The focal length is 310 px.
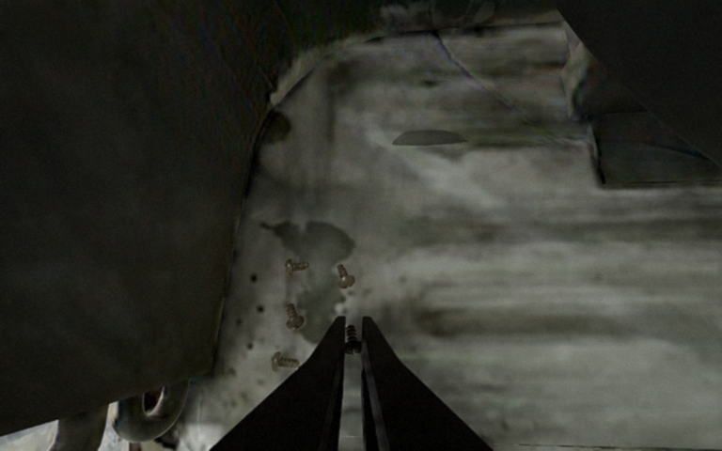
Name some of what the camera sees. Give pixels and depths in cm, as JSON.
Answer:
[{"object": "loose screw", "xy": [353, 346], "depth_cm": 10.8}]

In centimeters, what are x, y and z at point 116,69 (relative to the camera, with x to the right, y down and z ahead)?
(-6.2, -4.0, 7.8)

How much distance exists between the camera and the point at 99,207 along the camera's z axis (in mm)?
75

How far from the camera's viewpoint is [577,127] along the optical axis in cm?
15.4

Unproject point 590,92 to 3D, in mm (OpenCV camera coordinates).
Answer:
(103, -60, 137)

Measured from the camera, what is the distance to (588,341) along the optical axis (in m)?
0.12

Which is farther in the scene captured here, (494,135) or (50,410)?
(494,135)

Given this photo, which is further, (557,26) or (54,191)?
(557,26)

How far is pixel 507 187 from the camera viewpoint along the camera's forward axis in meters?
0.14

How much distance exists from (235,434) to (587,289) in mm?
140

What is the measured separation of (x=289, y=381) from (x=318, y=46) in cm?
16.9

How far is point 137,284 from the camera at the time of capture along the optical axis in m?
0.09

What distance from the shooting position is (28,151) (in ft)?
0.20

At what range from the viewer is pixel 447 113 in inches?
6.33

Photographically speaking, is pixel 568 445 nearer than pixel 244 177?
Yes

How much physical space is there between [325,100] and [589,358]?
0.555ft

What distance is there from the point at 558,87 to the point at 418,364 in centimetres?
15.3

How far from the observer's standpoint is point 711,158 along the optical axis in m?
0.08
